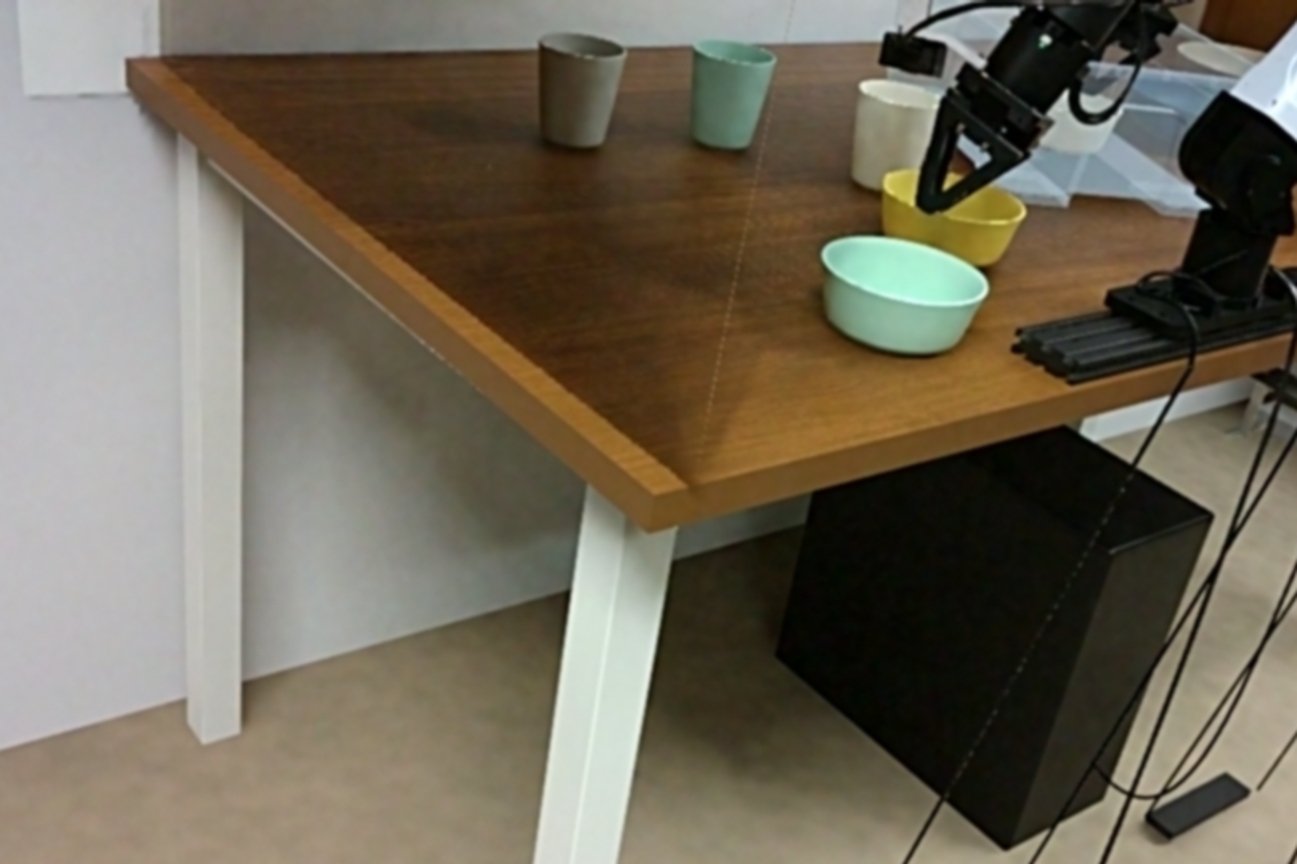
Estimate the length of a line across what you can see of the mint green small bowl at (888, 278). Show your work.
Actual size ≈ 10.6 cm
Endpoints: (823, 278), (972, 315)
Size in the image = sqrt((972 - 823)^2 + (315 - 278)^2) = 154 px
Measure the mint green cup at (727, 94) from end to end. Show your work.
Actual size ≈ 10.7 cm
Endpoints: (718, 149), (736, 41)
Size in the image = sqrt((736 - 718)^2 + (149 - 41)^2) = 109 px
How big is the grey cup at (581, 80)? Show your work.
Actual size ≈ 10.6 cm
Endpoints: (581, 34), (581, 149)
Size in the image = 149 - 34 = 115 px
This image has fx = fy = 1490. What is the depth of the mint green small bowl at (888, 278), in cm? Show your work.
Distance = focal length * actual size / size in the image = 1490 * 10.6 / 154 = 102.6 cm
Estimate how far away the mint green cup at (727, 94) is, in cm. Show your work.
Distance = focal length * actual size / size in the image = 1490 * 10.7 / 109 = 146.3 cm
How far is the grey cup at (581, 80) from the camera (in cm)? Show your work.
Distance = focal length * actual size / size in the image = 1490 * 10.6 / 115 = 137.3 cm
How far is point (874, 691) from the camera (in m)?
1.847
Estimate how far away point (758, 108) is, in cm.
137.1
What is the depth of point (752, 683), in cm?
193.3
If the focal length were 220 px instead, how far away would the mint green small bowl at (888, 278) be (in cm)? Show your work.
Distance = focal length * actual size / size in the image = 220 * 10.6 / 154 = 15.1 cm
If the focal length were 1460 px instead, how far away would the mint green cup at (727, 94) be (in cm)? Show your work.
Distance = focal length * actual size / size in the image = 1460 * 10.7 / 109 = 143.3 cm
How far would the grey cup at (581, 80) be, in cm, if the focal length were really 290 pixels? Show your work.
Distance = focal length * actual size / size in the image = 290 * 10.6 / 115 = 26.7 cm
